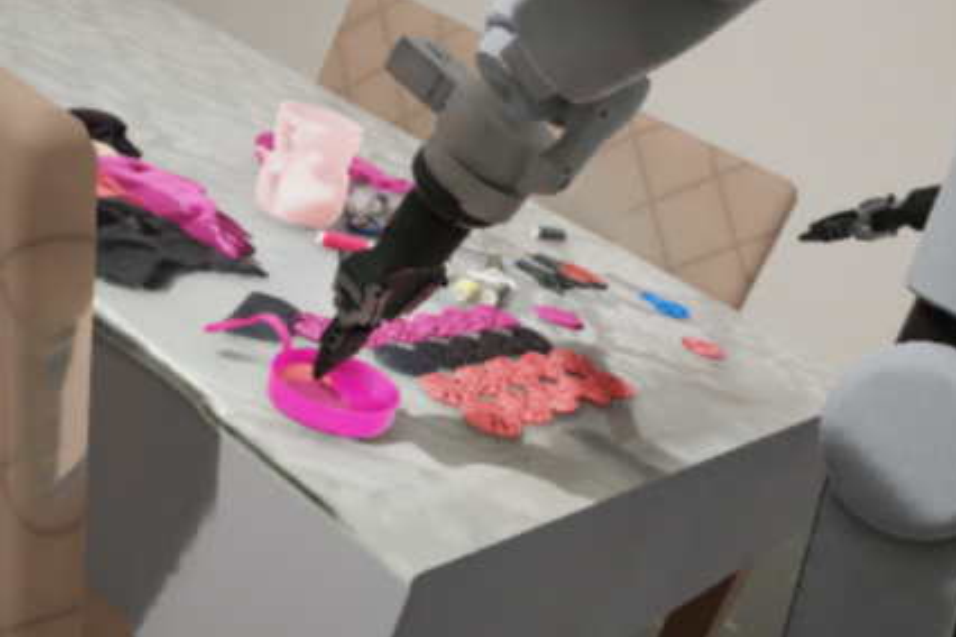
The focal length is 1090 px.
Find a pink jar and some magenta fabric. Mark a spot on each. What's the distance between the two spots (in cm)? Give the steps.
Pink jar: pixel (319, 162), depth ~ 113.2 cm
Magenta fabric: pixel (221, 234), depth ~ 99.3 cm
Difference across the image ~ 10.5 cm
Depth difference = 113.2 - 99.3 = 13.9 cm
Total distance = sqrt(difference across the image**2 + depth difference**2) = sqrt(10.5**2 + 13.9**2) = 17.4 cm
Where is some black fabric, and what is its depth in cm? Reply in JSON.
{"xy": [153, 247], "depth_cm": 91.5}
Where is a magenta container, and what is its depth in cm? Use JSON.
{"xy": [364, 420], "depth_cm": 77.2}
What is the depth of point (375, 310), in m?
0.741
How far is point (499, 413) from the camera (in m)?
0.892
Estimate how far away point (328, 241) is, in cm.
112.4
